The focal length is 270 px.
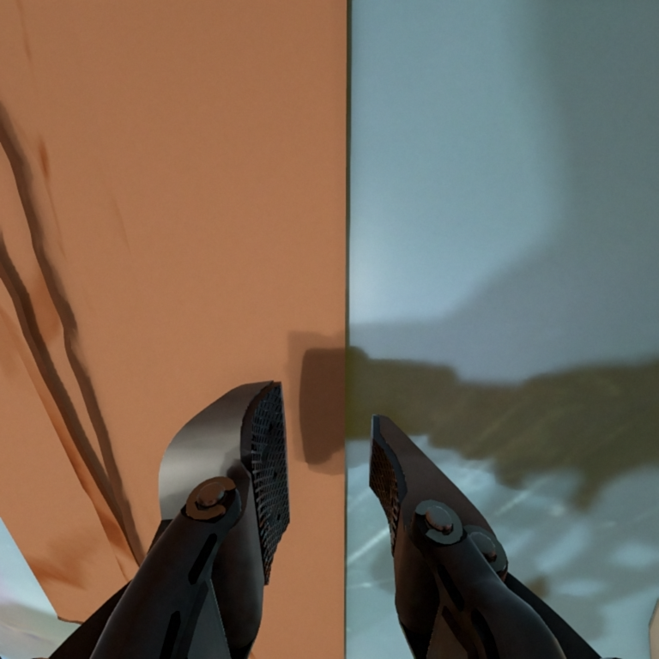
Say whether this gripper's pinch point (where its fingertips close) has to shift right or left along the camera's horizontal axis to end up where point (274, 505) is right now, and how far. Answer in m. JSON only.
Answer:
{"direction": "left", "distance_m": 0.017}

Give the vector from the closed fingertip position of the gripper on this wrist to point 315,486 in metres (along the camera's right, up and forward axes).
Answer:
(-0.006, -0.035, 0.016)

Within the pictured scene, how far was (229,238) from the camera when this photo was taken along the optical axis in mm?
94

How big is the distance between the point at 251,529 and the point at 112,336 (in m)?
0.104

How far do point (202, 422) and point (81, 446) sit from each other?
0.133 metres

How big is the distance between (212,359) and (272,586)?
0.146m

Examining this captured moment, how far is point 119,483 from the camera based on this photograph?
147 millimetres

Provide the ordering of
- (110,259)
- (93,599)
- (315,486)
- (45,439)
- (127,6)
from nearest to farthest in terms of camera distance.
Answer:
(127,6), (110,259), (315,486), (45,439), (93,599)

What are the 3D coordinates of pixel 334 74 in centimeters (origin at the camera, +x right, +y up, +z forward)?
(0.1, 7.0, 7.4)

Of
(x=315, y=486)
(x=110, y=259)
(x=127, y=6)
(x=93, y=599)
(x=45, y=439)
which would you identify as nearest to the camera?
(x=127, y=6)

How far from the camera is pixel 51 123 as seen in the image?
0.299ft

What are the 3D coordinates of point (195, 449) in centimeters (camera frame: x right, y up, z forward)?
(-3.0, -2.7, 6.0)

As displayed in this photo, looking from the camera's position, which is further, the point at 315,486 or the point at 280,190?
the point at 315,486

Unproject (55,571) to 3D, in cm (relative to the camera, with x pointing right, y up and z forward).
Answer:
(-20.4, -18.0, 20.1)

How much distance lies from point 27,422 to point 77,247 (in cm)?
11.6

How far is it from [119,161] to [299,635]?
0.267 m

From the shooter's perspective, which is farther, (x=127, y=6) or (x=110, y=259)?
(x=110, y=259)

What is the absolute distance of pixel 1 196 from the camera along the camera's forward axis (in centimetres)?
10.5

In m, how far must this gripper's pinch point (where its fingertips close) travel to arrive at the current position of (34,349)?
0.139

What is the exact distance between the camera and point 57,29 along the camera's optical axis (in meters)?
0.082

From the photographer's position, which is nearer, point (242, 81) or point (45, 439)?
point (242, 81)

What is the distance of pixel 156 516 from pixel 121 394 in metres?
0.081

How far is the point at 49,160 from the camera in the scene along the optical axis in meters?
0.095

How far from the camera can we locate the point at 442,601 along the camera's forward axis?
0.154 feet

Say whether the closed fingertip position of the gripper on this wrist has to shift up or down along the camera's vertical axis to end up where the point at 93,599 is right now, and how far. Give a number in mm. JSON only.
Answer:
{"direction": "down", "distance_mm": 168}

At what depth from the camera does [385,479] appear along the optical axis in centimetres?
8.3

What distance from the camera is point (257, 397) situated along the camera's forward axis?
7.2 cm
